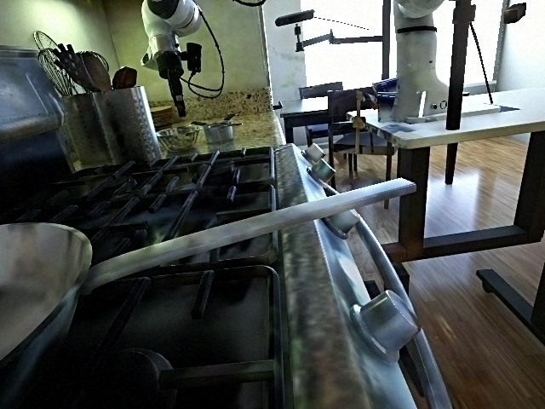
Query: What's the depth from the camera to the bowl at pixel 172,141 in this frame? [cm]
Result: 89.3
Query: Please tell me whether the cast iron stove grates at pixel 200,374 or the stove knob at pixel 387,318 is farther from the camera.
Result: stove knob
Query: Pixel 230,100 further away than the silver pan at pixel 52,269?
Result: yes
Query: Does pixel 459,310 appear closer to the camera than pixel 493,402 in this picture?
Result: no
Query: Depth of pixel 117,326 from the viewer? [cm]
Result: 24.8
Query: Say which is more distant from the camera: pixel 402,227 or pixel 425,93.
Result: pixel 402,227
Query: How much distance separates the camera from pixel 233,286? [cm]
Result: 32.0
